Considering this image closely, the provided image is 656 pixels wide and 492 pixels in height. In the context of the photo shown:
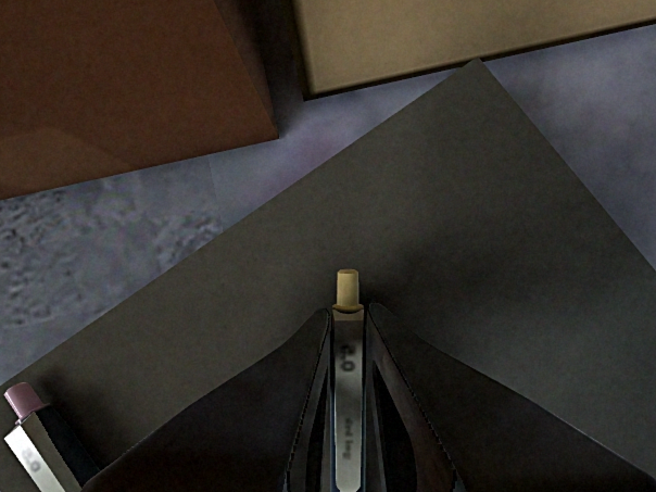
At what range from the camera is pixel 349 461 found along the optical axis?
8.8 centimetres

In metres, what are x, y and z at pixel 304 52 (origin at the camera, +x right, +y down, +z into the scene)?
(-0.008, -0.072, 0.127)

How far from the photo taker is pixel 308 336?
0.239 feet

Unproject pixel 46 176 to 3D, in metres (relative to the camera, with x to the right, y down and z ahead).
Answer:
(-0.121, -0.030, 0.149)

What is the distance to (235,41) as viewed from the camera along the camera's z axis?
0.10m

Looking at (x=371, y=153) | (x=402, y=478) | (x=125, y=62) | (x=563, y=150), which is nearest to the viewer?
(x=402, y=478)

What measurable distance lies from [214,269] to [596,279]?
0.428ft

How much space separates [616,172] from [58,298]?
267mm

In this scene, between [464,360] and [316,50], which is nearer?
[464,360]

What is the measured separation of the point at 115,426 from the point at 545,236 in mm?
160

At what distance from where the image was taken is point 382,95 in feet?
0.52

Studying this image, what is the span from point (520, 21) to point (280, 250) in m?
0.13

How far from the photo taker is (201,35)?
9.1cm

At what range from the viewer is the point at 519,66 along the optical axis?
0.16 meters

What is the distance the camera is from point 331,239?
11.3 centimetres

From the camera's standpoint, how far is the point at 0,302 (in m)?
0.16

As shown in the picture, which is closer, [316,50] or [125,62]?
[125,62]

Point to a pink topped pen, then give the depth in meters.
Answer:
[36,429], 0.102 meters
